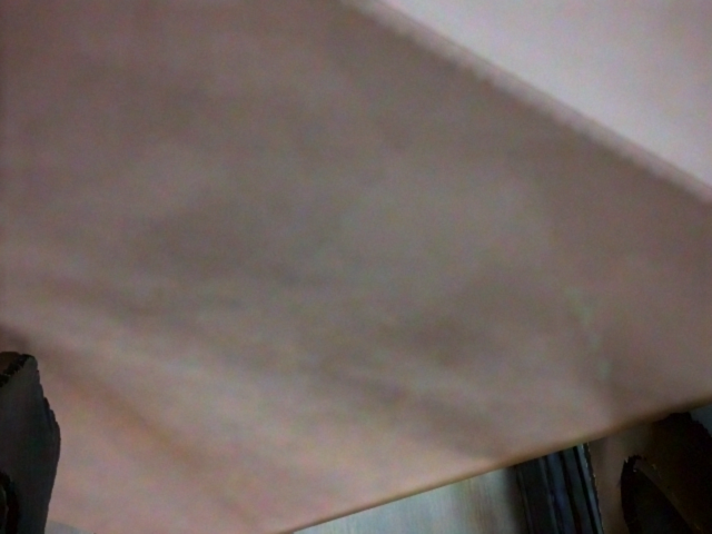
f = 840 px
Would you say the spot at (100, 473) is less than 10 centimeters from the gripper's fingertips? Yes.
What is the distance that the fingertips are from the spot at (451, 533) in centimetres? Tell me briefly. About 28.5 centimeters straight-line.
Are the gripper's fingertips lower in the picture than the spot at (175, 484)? No.
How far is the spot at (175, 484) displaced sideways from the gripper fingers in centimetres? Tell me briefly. Close to 2.6 centimeters to the left.
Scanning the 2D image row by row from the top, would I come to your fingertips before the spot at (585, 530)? Yes.
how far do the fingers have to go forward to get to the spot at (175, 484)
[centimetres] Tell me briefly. Around 1.9 centimeters forward.
